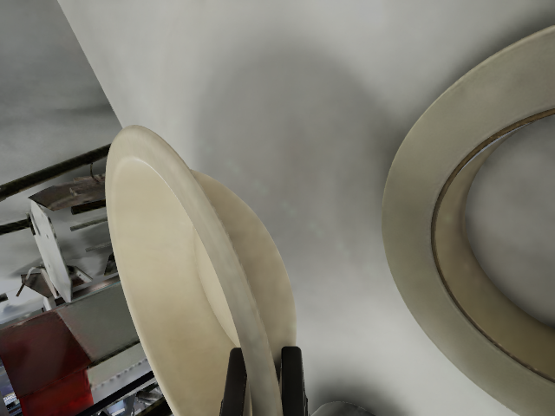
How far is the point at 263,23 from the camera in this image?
0.178 meters

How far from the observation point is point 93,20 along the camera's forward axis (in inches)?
12.66

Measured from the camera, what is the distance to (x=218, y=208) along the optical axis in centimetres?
12.5

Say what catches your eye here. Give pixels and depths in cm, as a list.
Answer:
- tape roll (505, 338): 11.4 cm
- beige bowl (199, 307): 21.5 cm

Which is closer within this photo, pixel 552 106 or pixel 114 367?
pixel 552 106

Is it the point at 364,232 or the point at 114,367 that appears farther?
the point at 114,367

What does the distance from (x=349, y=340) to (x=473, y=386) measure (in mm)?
62

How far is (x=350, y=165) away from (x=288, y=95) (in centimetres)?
4.9

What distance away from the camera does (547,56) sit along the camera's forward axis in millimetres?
85

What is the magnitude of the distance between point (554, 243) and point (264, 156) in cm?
13.7

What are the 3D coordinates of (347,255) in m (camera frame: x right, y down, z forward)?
(0.035, 0.024, 0.179)

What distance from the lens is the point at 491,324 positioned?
117 millimetres

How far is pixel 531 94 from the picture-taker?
8.9 centimetres

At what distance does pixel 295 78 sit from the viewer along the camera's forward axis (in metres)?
0.173

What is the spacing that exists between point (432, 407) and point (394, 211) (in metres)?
0.105

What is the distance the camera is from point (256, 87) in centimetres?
19.4

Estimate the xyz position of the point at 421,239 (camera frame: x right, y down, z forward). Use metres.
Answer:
(0.049, 0.011, 0.121)

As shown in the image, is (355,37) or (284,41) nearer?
(355,37)
